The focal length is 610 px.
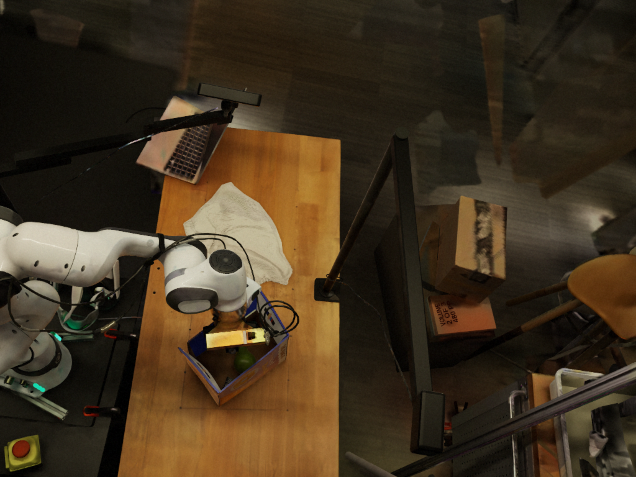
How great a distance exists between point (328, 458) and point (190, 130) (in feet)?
3.832

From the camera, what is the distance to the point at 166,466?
1651mm

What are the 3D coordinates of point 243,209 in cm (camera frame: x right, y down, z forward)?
(-24.6, -9.6, 202.4)

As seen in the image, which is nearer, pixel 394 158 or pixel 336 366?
pixel 394 158

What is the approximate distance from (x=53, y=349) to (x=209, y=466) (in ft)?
1.717

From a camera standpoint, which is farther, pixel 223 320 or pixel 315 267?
pixel 315 267

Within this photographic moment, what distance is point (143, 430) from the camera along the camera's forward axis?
168.1 centimetres

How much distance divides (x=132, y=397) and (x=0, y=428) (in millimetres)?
376

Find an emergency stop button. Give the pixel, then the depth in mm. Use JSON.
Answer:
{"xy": [20, 448], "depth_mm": 1604}

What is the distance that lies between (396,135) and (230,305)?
0.526 metres

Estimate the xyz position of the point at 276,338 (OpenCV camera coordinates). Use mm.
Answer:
(-113, 273, 1671)

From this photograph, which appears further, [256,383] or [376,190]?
[256,383]

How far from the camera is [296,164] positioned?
84.31 inches

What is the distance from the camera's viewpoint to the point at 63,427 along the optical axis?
68.18 inches

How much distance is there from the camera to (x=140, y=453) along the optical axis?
1655 millimetres

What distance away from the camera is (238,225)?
6.542 feet

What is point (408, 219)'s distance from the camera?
1.109m

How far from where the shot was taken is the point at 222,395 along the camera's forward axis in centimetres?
159.8
